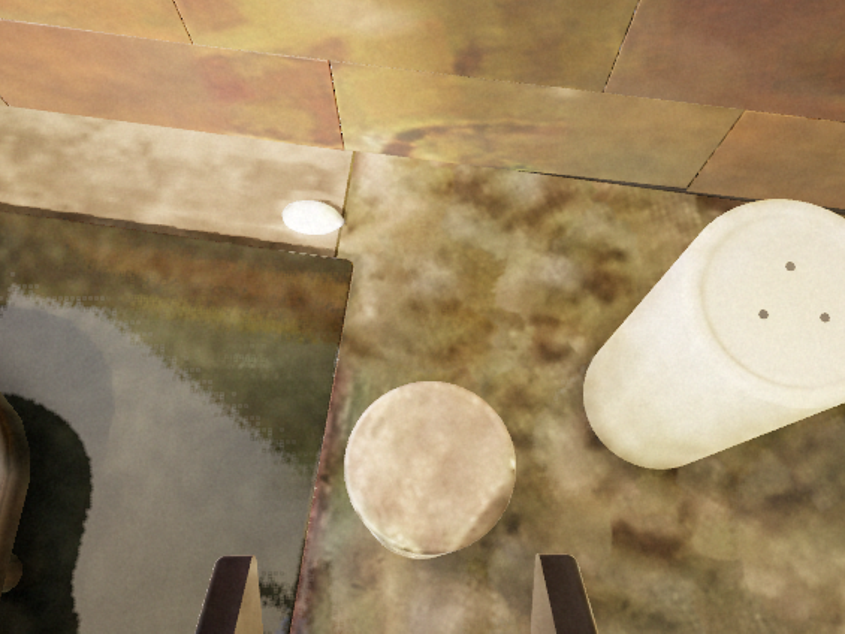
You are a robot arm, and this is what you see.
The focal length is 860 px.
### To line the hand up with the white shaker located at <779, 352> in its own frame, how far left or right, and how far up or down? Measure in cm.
The gripper should go 6.4 cm right and 4.0 cm up.

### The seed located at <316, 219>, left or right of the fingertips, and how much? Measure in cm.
Probably 2.4 cm left.

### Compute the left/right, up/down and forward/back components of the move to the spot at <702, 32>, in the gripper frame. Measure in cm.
In the end effector's own frame, reaching the spot at <702, 32> takes a move of 6.2 cm right, 8.4 cm up and 6.9 cm forward.

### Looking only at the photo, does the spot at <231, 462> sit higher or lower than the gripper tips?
The spot at <231, 462> is higher in the photo.

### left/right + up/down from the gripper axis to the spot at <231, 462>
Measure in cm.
The sideways and vertical offset from the gripper's axis to the spot at <231, 462> is 4.4 cm left and 2.1 cm down.

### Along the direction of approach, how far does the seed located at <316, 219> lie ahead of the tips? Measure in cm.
11.4 cm more.

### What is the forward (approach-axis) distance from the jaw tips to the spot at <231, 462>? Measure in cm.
About 6.8 cm, forward only.

